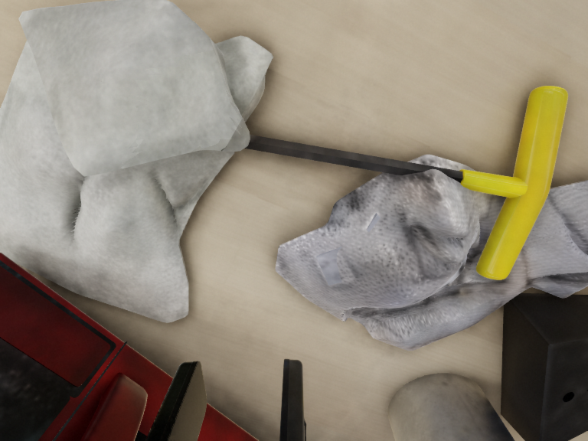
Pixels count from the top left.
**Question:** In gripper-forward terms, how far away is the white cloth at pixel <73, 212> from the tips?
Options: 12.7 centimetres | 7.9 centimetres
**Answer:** 12.7 centimetres

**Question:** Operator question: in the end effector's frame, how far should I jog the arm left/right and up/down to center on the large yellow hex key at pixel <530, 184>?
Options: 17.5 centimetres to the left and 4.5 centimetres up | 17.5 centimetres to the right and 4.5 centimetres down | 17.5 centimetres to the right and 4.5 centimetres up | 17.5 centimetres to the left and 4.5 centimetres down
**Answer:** 17.5 centimetres to the right and 4.5 centimetres up

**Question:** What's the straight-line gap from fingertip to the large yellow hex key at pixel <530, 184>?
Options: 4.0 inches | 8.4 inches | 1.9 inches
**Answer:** 8.4 inches

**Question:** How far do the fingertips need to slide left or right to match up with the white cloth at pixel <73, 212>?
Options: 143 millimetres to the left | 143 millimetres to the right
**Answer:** 143 millimetres to the left

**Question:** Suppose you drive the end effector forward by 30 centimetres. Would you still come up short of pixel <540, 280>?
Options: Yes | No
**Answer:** No

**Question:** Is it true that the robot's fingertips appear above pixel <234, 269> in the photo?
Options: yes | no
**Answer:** no

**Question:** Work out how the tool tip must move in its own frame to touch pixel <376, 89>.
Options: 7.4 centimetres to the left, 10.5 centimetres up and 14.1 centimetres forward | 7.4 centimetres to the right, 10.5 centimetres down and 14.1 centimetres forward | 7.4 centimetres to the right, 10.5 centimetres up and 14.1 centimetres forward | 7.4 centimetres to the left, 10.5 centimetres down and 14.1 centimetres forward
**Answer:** 7.4 centimetres to the right, 10.5 centimetres up and 14.1 centimetres forward

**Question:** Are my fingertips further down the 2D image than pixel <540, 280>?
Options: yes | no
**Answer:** yes

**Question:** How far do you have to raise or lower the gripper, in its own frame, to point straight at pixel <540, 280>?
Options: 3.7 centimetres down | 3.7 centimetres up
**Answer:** 3.7 centimetres down

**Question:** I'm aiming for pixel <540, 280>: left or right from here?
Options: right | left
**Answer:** right

